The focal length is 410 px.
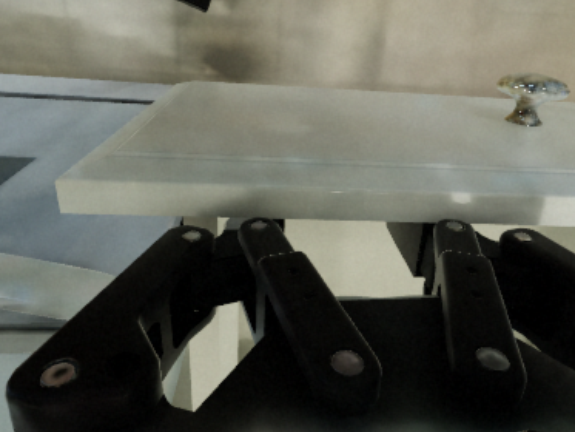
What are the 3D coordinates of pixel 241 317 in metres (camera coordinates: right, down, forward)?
(-0.031, 0.067, 0.296)

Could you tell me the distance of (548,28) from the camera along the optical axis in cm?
88.0

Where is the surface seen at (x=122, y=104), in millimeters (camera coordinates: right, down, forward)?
(-266, -186, 669)

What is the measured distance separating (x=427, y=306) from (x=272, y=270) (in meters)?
0.037

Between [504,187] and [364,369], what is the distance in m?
0.088

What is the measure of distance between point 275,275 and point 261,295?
11mm

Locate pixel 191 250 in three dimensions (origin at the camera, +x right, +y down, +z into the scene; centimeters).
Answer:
(-2.4, 0.8, 10.9)

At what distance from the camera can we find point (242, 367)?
0.080 m

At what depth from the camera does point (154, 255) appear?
107 millimetres

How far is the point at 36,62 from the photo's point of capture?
2.947 feet

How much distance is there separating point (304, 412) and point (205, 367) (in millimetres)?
121

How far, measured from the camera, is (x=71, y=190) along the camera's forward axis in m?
0.121

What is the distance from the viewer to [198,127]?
15.6 centimetres

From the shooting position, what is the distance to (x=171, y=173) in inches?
4.87

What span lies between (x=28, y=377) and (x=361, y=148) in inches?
4.32

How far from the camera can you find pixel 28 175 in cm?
42.9

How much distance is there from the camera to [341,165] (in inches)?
5.13
